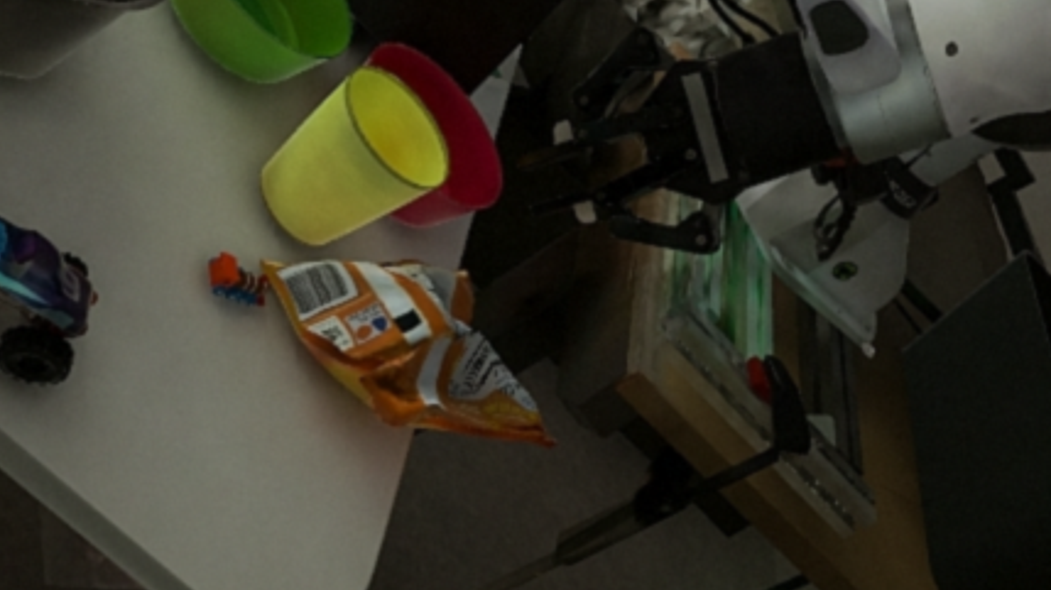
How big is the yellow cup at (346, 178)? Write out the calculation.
Real size ≈ 10.5 cm
Edges: (289, 236), (422, 103)
Size in pixels = √((422 - 289)² + (236 - 103)²) = 188 px
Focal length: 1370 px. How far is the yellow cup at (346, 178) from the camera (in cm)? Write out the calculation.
Depth = focal length × real size / size in pixels = 1370 × 10.5 / 188 = 76.5 cm
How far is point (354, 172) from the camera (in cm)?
70.4
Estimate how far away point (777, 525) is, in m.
1.130
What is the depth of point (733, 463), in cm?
110.8
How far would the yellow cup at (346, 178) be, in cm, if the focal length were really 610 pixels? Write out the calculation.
Depth = focal length × real size / size in pixels = 610 × 10.5 / 188 = 34.1 cm
